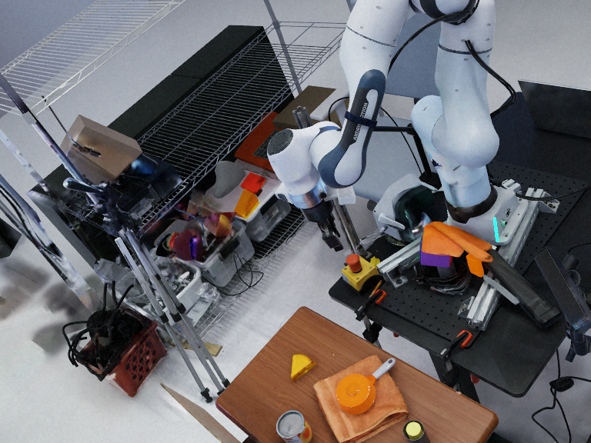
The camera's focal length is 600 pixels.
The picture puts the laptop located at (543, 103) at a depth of 1.74m.
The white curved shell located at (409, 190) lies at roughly 1.70m from the camera.
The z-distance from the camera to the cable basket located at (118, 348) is 2.51m.
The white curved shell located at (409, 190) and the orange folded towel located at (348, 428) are 0.71m apart.
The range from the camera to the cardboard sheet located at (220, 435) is 1.28m.
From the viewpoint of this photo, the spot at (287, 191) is 1.36m away.
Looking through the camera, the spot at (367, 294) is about 1.63m away.
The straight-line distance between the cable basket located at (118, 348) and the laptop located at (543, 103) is 1.88m.
